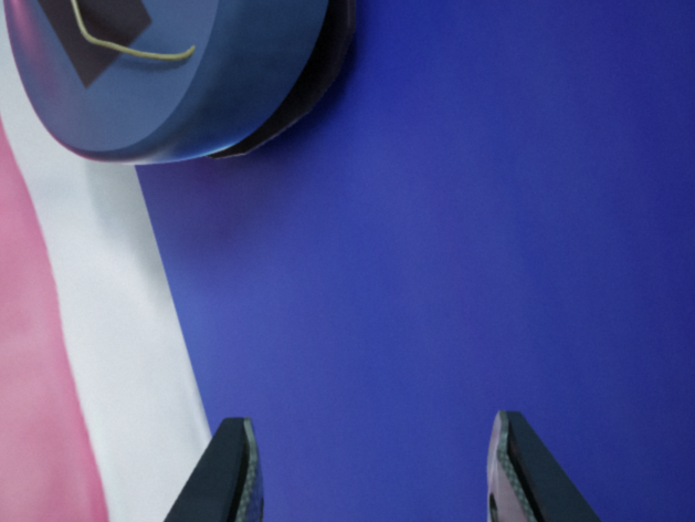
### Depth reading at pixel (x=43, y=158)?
32.4 cm

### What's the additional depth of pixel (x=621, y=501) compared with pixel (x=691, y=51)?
2.7 cm

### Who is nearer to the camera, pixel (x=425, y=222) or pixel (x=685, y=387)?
Pixel (x=685, y=387)

